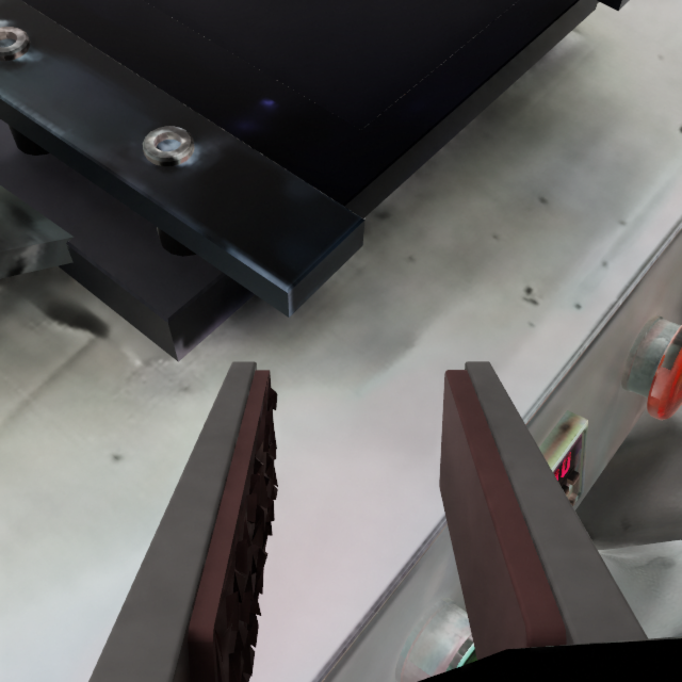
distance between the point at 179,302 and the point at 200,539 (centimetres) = 16
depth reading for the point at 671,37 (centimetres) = 33
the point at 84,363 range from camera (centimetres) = 24
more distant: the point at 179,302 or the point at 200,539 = point at 179,302
